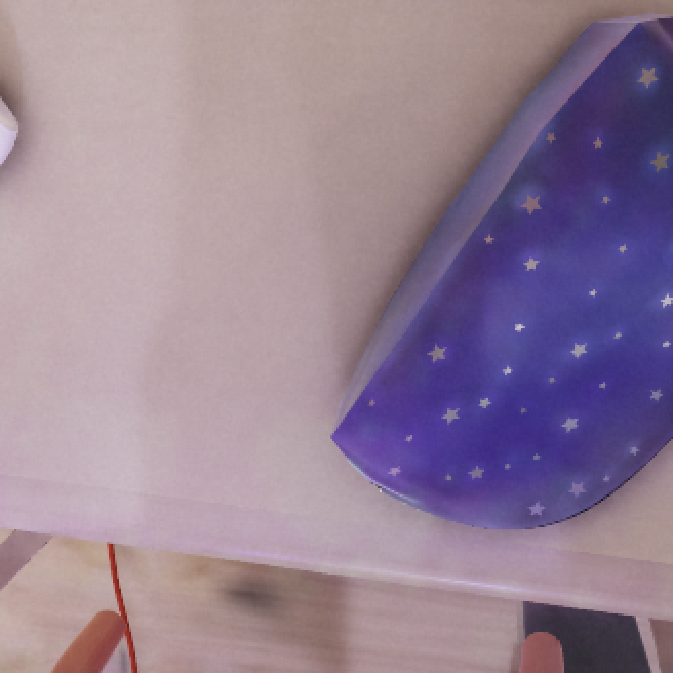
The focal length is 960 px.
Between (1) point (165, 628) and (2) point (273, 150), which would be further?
(1) point (165, 628)

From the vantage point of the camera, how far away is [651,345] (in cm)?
34.6

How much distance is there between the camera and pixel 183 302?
0.397 m

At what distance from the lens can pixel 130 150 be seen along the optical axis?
389 millimetres

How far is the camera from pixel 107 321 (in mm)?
404

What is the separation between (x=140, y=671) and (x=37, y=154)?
3.540 feet

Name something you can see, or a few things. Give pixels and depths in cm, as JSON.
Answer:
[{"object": "dark blue starry pouch", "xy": [522, 306], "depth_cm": 32.4}]

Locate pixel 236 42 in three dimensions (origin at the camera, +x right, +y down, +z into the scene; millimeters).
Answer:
(-38, -113, 374)

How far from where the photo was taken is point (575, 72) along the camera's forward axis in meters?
0.320

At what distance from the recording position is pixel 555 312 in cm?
32.8

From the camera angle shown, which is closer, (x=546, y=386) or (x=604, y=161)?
(x=604, y=161)

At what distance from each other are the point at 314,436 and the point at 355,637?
3.056 ft

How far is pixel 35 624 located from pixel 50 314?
105.2cm

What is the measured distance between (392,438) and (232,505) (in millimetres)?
103

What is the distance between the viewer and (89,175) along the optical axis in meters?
0.393

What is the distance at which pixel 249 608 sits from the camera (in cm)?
127.6

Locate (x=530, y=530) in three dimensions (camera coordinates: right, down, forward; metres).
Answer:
(0.080, 0.080, 0.392)
